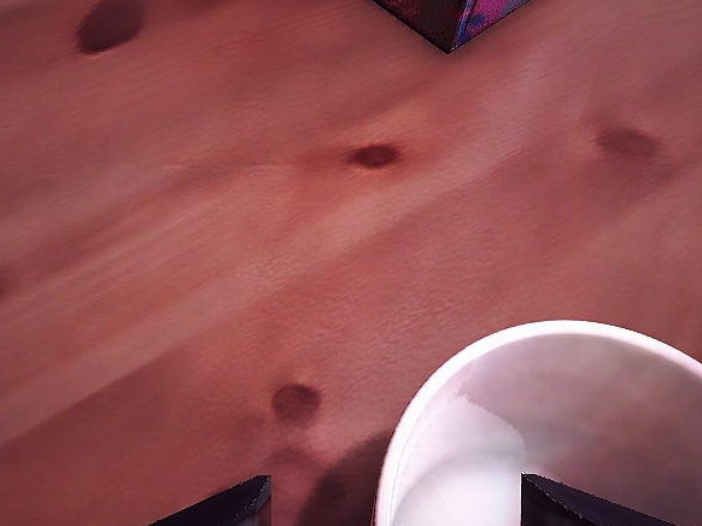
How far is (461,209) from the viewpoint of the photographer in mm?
239

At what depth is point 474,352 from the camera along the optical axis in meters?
0.121

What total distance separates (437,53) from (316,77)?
5.8cm

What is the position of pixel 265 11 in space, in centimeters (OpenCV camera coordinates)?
(-3.9, -11.6, 28.9)

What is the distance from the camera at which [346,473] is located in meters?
0.186

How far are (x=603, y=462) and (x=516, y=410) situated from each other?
2.7cm

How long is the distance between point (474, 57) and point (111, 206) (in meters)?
0.170

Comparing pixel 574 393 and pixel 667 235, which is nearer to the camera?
pixel 574 393

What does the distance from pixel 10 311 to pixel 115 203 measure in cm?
5.1

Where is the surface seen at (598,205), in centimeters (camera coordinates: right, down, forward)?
(9.7, -2.2, 24.5)

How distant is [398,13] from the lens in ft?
0.952

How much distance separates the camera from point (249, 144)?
247mm

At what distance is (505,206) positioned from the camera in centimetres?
24.1

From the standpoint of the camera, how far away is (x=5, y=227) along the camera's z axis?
219mm

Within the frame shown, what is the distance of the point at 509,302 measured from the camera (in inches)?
8.65

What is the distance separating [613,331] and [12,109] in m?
0.234

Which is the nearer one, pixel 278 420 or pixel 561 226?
pixel 278 420

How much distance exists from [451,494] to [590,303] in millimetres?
88

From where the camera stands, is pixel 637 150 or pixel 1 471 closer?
pixel 1 471

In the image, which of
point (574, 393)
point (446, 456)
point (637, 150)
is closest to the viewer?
point (574, 393)

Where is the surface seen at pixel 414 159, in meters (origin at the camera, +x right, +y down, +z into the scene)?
(0.025, -0.041, 0.250)

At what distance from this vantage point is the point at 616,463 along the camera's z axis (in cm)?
15.6

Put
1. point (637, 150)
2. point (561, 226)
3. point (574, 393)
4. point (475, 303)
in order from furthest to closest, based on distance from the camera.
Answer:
point (637, 150) → point (561, 226) → point (475, 303) → point (574, 393)
